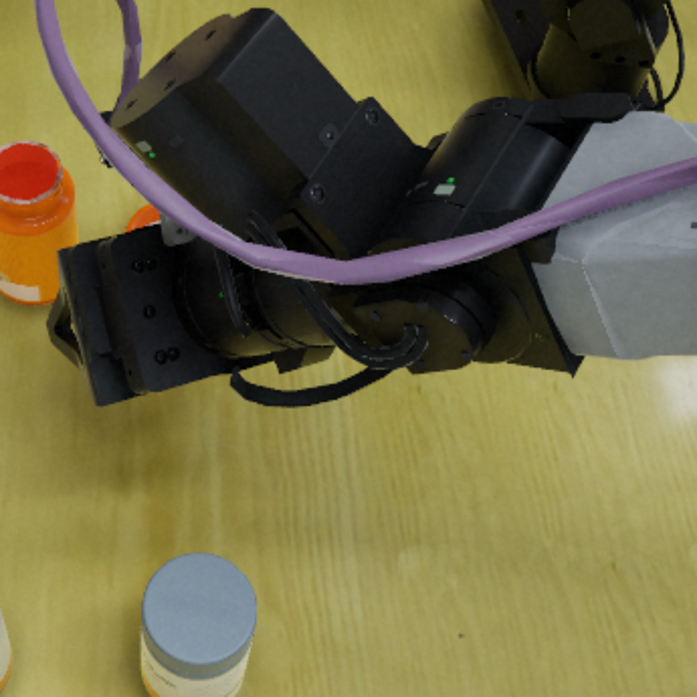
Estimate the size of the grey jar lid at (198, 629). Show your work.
Actual size: about 5.2 cm
Opposite edges: (198, 552), (198, 674)
Size in pixels = 674 - 552 = 122 px
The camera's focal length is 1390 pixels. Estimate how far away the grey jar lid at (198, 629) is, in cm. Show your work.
Distance from the camera = focal length * actual size / size in pixels = 1390 * 5.2 / 122 = 59.2 cm
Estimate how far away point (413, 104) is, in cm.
86.4
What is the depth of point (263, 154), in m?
0.456
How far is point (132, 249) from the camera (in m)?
0.560
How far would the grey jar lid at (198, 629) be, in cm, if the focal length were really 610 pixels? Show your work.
Distance from the camera = focal length * actual size / size in pixels = 610 * 5.2 / 122 = 26.0 cm
